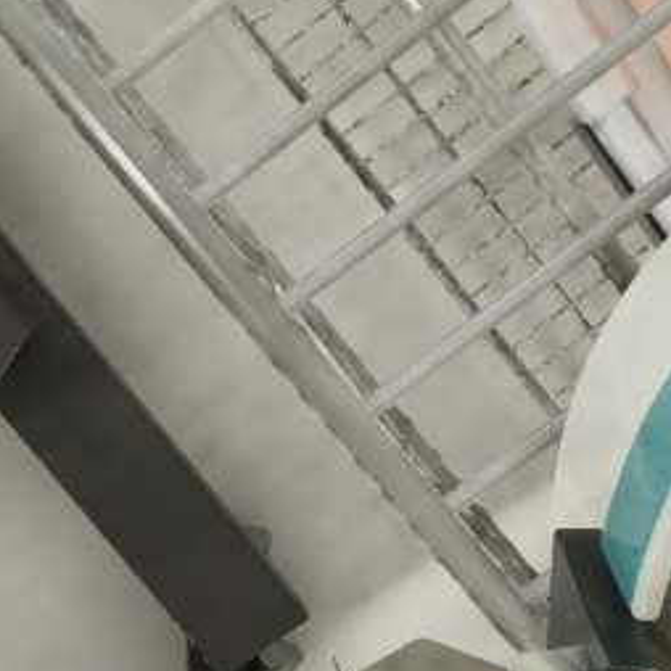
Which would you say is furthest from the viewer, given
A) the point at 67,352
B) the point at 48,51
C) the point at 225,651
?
the point at 225,651

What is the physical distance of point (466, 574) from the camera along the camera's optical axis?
211 millimetres

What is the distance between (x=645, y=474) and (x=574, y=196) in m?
0.064

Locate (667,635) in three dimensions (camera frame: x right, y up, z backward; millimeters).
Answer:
(32, -29, -139)

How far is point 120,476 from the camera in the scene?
0.885m

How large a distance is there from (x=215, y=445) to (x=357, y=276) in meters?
0.154

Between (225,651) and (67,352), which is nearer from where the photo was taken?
(67,352)

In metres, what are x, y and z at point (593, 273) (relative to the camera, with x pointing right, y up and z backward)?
(0.173, 0.042, -0.940)

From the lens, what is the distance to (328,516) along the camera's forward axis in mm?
977

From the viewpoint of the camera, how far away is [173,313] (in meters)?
0.934

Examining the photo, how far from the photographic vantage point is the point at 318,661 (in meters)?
1.006

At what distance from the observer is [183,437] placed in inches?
37.69

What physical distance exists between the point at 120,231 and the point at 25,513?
8.37 inches

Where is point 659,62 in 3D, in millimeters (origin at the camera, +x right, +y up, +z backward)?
(142, 120, -609)

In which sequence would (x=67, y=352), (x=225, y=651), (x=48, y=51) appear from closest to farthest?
(x=48, y=51) < (x=67, y=352) < (x=225, y=651)

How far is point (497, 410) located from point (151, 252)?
0.855 feet

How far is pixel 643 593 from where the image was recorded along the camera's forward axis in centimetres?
14.2

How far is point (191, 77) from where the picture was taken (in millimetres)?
894

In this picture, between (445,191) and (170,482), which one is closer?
(445,191)

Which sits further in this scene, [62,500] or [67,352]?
[62,500]

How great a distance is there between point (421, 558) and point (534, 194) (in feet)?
0.883

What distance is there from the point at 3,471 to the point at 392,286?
29.7 cm

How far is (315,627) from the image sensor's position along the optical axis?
999 millimetres
